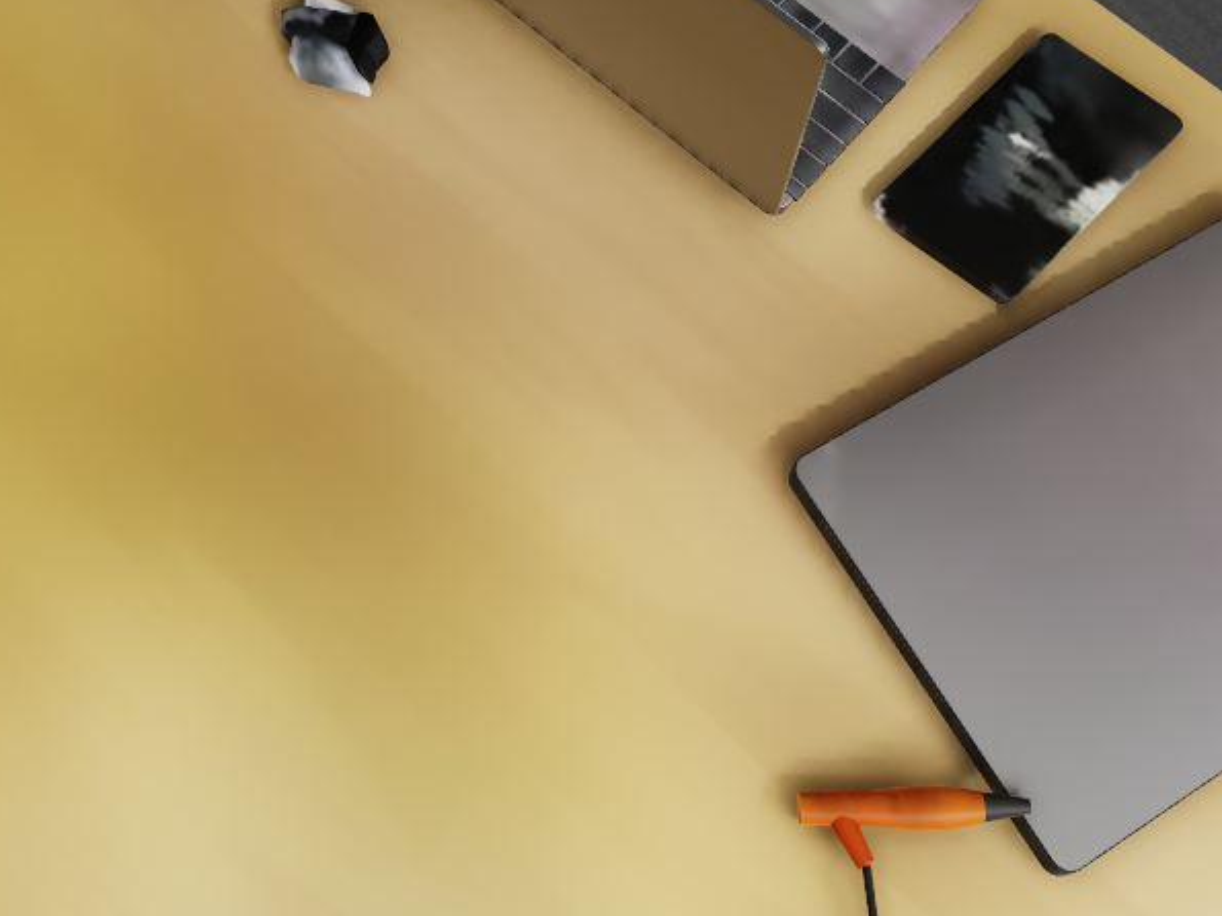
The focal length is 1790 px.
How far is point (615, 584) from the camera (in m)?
0.907
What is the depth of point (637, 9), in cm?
90.3
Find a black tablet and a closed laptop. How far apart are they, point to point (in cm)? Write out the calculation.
Black tablet: at (1015, 206), depth ≈ 101.5 cm
Closed laptop: at (1188, 559), depth ≈ 92.3 cm
Offset across the image ≈ 19.5 cm
Depth offset = 101.5 - 92.3 = 9.2 cm
Distance = sqrt(offset across the image^2 + depth offset^2) = sqrt(19.5^2 + 9.2^2) = 21.6 cm
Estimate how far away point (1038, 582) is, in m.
0.910
